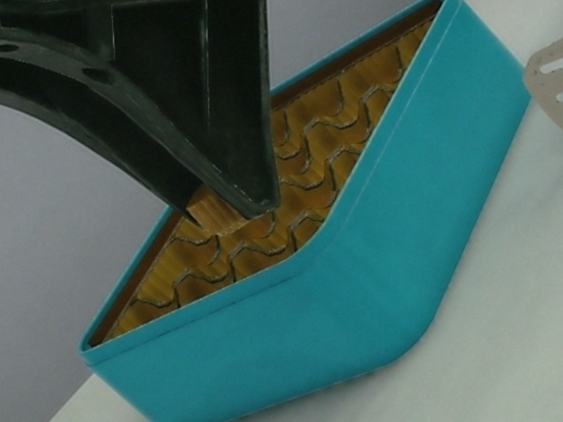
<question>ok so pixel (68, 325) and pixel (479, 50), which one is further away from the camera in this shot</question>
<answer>pixel (68, 325)</answer>
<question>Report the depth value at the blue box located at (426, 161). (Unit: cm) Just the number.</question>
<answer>60.2</answer>
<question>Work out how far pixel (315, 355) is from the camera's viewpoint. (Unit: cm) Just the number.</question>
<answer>58.9</answer>
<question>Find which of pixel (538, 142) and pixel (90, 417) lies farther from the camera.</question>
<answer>pixel (90, 417)</answer>
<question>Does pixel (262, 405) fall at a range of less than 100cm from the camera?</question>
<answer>yes</answer>
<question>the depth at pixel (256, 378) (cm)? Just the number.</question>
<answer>61.8</answer>
